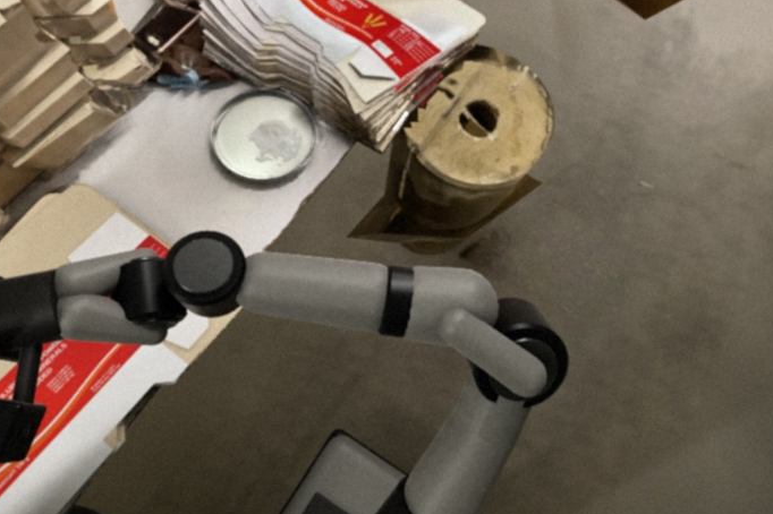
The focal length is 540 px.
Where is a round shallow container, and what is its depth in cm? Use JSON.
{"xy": [245, 123], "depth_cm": 79.4}
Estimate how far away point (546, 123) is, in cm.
125.8
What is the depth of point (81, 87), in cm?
65.8
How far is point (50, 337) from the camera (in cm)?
41.8
